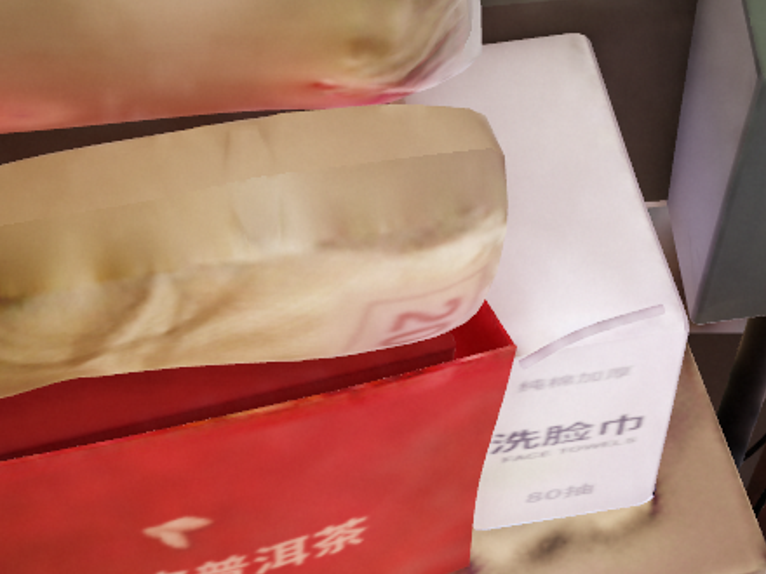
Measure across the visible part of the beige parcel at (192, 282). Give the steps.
Real size: about 9.2 cm
Endpoints: (171, 132), (205, 365)
Apparent size = sqrt((205 - 171)^2 + (365 - 132)^2) = 235 px
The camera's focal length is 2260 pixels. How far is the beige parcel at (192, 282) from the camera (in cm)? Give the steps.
Depth = focal length * real size / apparent size = 2260 * 9.2 / 235 = 88.5 cm
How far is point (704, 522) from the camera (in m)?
1.068
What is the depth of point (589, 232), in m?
0.979
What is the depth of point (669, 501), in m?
1.074
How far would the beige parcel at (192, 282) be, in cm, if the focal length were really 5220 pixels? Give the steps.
Depth = focal length * real size / apparent size = 5220 * 9.2 / 235 = 204.4 cm
